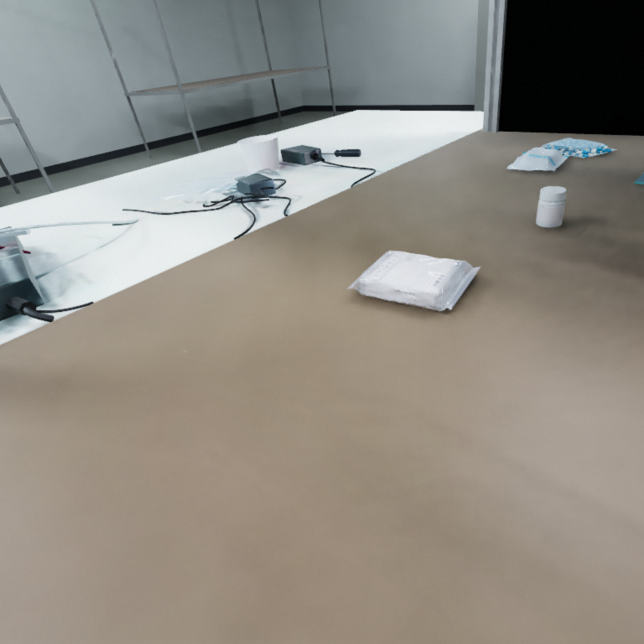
Prompt: I'm wondering how far the white wrapped package located at column 423, row 274 is from the small white bottle located at column 545, row 209. In centimeters, please.
Response: 23.8 cm

Prompt: how long is the thing, the white wrapped package
In centimeters, please.
Response: 11.0 cm

Prompt: Of the white wrapped package and the small white bottle, which is a longer way from the camera?
Response: the small white bottle

